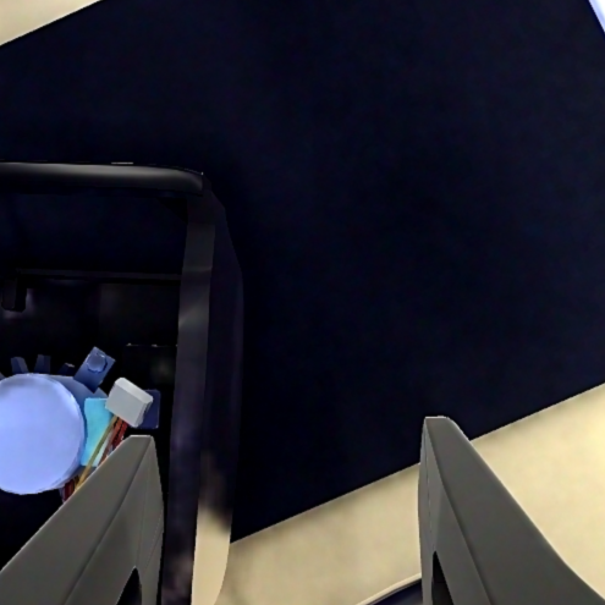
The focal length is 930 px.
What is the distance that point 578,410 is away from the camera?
0.260 metres

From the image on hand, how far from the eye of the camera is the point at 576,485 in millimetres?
258

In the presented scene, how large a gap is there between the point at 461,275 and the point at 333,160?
5.0cm

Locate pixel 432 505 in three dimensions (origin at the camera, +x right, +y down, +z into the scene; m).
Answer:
(0.014, 0.021, 0.098)

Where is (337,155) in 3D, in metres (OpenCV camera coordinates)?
(0.010, -0.043, 0.274)

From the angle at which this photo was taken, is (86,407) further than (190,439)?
Yes

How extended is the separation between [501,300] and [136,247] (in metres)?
0.108

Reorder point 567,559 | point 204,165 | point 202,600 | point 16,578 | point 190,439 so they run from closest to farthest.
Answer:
point 16,578 → point 190,439 → point 202,600 → point 567,559 → point 204,165

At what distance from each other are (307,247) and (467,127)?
5.8 cm

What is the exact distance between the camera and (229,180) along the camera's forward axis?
0.907ft

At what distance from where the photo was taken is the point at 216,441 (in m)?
0.220

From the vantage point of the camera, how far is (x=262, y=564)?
0.870ft

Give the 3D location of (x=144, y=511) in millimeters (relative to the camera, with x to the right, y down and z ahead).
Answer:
(-17, 23, 104)

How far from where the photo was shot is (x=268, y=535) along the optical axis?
266 mm

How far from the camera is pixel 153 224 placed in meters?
0.278

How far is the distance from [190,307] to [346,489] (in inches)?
3.36

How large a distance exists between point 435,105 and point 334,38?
3.7 cm

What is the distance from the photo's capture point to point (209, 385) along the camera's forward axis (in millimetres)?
206

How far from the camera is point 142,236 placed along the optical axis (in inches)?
10.92

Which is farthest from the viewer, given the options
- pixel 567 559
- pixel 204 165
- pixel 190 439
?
pixel 204 165

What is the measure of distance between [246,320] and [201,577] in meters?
0.081

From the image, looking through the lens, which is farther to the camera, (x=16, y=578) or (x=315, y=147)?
(x=315, y=147)

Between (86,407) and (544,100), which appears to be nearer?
(86,407)
